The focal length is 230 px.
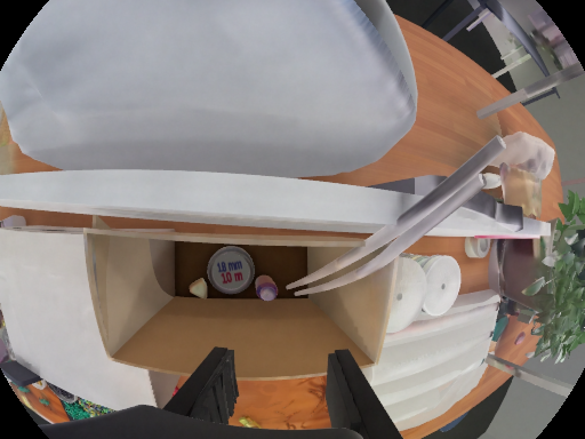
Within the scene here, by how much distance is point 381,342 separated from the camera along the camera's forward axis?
0.131 meters

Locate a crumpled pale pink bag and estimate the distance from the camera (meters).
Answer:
(517,153), 0.260 meters

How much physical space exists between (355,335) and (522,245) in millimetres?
478

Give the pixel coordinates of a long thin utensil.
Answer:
(346, 258)

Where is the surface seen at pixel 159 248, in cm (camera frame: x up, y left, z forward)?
(-3.3, 15.1, 22.4)

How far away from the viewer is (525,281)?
11.12 inches

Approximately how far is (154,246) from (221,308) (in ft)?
0.347

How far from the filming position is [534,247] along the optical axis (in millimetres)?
273

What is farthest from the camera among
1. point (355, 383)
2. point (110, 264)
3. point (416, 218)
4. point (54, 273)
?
point (54, 273)

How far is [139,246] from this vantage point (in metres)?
0.174

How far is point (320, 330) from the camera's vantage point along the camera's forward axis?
194 millimetres

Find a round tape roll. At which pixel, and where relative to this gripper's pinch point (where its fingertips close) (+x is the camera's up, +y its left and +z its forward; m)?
[222,270], offset (0.008, 0.084, 0.185)

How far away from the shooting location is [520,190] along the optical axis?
0.307m

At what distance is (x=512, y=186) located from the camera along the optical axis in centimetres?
30.9

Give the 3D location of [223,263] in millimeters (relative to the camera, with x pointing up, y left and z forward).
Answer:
(-55, 87, 272)

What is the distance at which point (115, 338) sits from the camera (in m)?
0.110

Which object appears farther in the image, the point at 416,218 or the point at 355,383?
the point at 416,218

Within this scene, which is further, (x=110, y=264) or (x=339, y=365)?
(x=110, y=264)

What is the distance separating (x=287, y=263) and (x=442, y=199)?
0.251m

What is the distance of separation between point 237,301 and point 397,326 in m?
0.201
